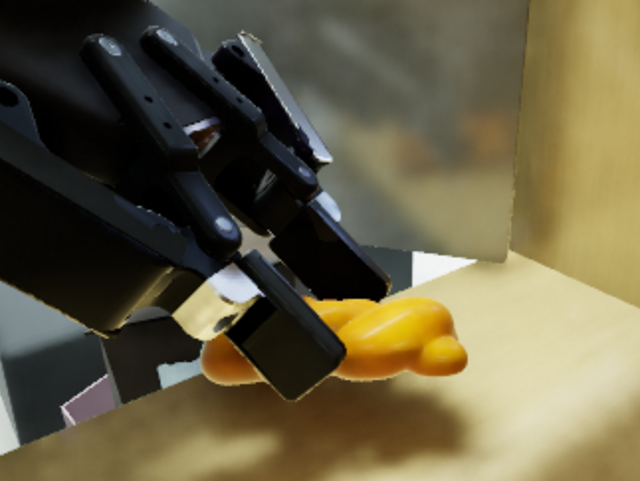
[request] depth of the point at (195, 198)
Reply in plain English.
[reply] Along the camera's viewing axis, the point at (195, 198) is 16.4 cm out.
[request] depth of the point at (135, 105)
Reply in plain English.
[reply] Along the camera's viewing axis, the point at (135, 105) is 16.6 cm out.
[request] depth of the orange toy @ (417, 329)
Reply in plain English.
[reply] Along the camera's viewing axis, the orange toy @ (417, 329) is 17.4 cm out.
